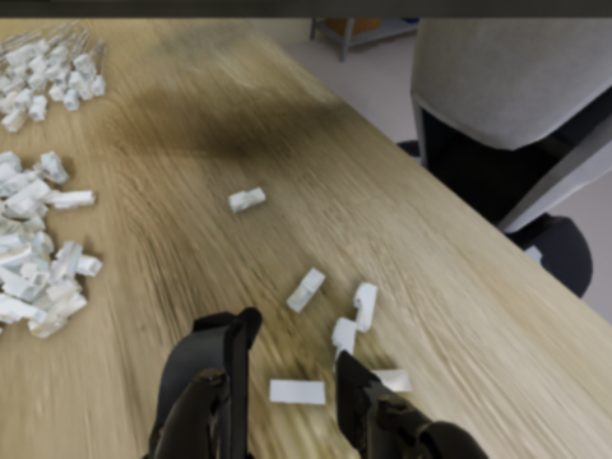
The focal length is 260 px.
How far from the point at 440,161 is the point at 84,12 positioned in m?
0.70

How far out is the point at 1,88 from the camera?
219 mm

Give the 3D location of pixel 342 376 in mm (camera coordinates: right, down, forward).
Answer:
(11, 56, 102)

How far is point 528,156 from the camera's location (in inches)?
21.05

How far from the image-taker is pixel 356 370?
107 millimetres

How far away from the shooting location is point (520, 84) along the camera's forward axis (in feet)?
0.75

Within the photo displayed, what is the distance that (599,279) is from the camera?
1115 mm

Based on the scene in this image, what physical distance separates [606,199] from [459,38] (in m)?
1.60

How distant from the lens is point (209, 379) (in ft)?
0.21

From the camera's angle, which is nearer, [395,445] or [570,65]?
[395,445]

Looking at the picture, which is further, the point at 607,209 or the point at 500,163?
the point at 607,209

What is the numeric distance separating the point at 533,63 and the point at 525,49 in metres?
0.01

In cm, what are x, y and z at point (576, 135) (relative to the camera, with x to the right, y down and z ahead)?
(22.5, -8.0, 26.5)

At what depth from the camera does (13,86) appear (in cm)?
22.4

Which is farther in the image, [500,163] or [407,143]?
[407,143]

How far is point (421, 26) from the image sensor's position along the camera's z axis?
26.9 centimetres
